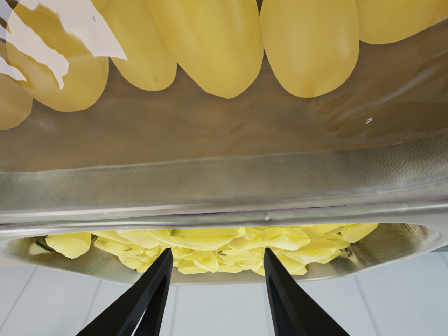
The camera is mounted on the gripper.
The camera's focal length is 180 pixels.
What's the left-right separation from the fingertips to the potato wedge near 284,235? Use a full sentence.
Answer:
To line the gripper up with the potato wedge near 284,235, it needs to move 0.055 m to the right.
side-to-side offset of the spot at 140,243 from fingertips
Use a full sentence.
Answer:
The lateral move that lines the hand up with the spot at 140,243 is 0.063 m to the left.
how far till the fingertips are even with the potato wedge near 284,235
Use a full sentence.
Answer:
Only counting the approach direction, the potato wedge near 284,235 is forward of the fingertip plane by 0.028 m.
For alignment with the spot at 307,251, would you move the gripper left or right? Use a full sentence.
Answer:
The side of the gripper that the spot at 307,251 is on is the right.
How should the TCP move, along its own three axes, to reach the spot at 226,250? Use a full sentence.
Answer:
The hand-frame displacement from the fingertips to the spot at 226,250 is 0.007 m to the right, 0.064 m down and 0.053 m forward.
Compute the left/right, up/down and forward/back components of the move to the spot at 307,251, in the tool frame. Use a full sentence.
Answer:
The fingertips will meet the spot at 307,251 after a gripper-frame move of 0.084 m to the right, 0.042 m down and 0.035 m forward.
